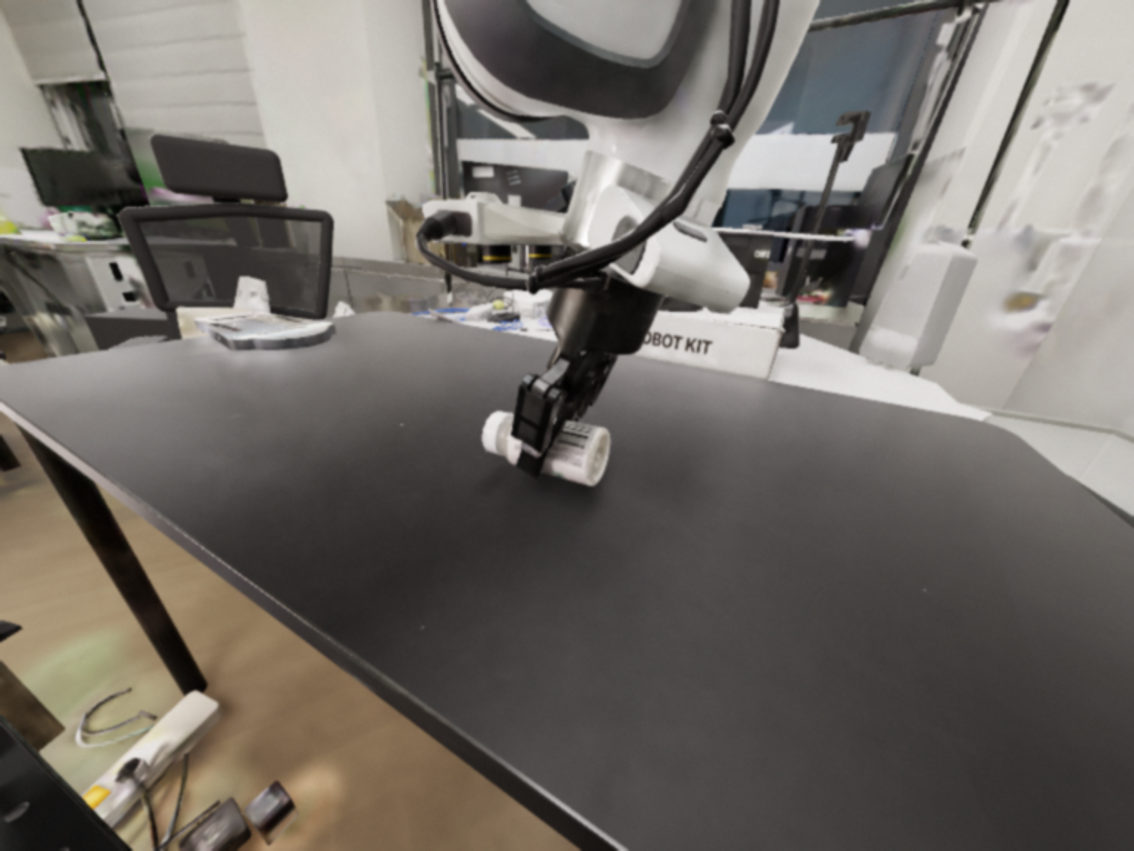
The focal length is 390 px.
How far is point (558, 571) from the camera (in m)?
0.271
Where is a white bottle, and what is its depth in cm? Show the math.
Position in the image: (586, 445)
Opposite edges: (570, 480), (586, 424)
Span in pixels = √((586 − 570)² + (480 − 424)²) = 58 px
Physical span ≈ 4.8 cm
Depth = focal length × physical span / span in pixels = 390 × 4.8 / 58 = 32.3 cm
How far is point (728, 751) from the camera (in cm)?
18.0
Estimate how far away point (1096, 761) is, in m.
0.184
